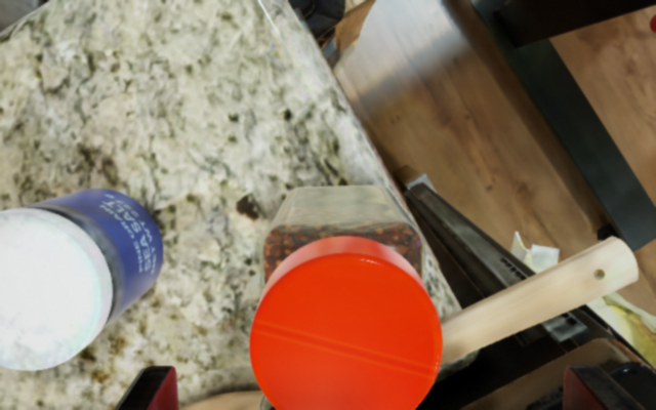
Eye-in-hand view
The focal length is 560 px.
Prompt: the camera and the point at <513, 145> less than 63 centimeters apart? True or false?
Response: False

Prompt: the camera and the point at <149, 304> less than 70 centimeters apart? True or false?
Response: True

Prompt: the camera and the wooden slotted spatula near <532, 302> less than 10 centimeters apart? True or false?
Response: False

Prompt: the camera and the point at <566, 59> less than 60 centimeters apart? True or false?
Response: False

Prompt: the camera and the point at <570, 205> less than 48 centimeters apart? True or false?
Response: False

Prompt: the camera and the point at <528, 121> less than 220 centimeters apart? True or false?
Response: True

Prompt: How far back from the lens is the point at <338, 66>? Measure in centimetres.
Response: 113.4

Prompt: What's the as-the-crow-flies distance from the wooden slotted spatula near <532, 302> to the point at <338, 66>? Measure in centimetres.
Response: 90.1

